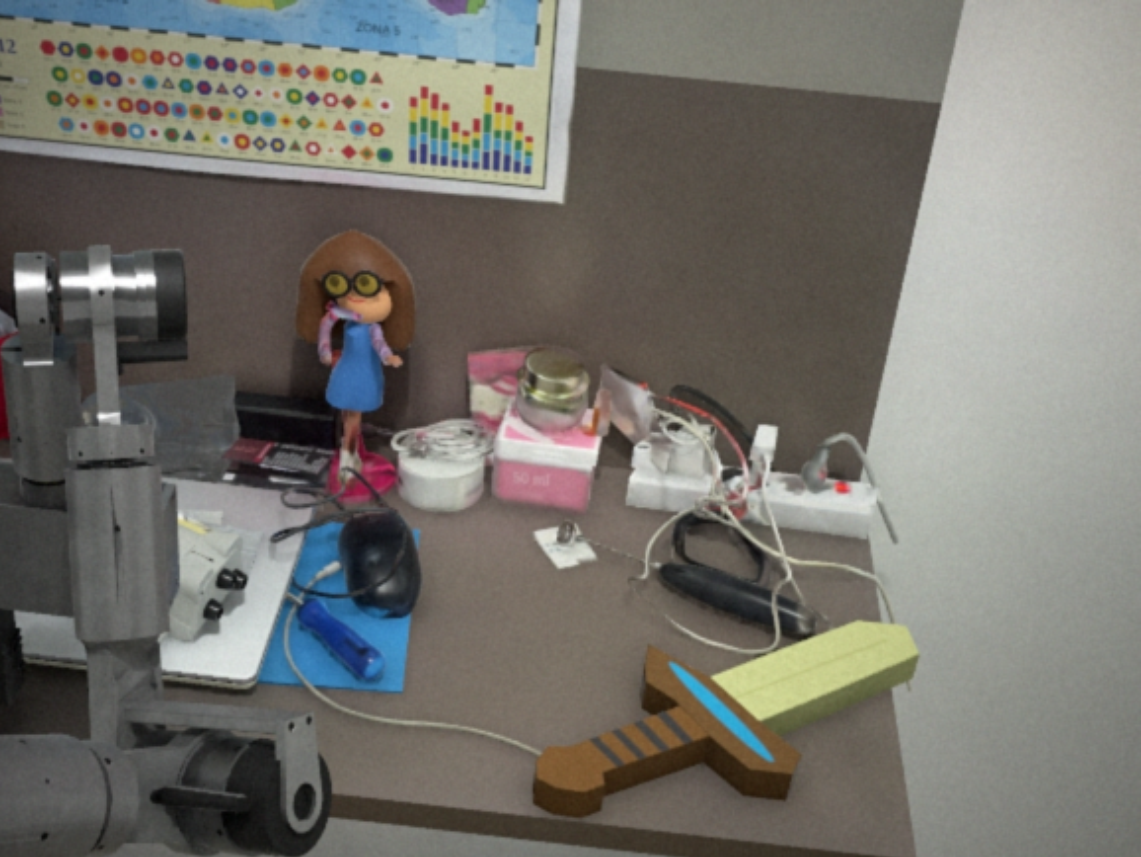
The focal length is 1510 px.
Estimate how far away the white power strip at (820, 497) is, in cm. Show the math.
Real size ≈ 8.3 cm
Edge pixels: (816, 530), (828, 446)
Apparent size = √((828 − 816)² + (530 − 446)²) = 85 px
Depth = focal length × real size ÷ apparent size = 1510 × 8.3 ÷ 85 = 147.4 cm
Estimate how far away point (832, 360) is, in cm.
140.5
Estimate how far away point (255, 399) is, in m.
1.472
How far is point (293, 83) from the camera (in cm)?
129.7
